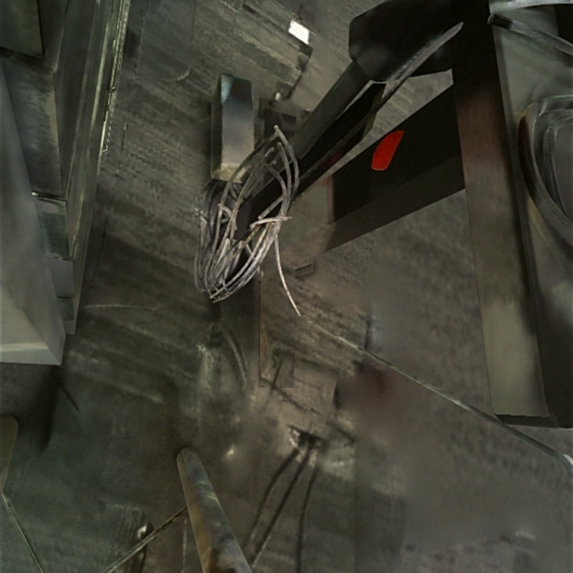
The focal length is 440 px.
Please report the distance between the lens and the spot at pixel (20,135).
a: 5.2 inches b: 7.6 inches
a
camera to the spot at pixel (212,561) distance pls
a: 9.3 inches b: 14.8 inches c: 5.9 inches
b
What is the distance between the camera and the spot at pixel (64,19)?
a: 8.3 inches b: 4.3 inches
b
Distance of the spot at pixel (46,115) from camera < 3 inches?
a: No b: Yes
a
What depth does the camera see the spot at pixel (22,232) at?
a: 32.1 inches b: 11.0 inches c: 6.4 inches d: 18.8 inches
c
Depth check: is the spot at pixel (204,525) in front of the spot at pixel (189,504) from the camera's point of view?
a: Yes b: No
a
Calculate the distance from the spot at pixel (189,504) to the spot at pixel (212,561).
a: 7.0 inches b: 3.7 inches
a
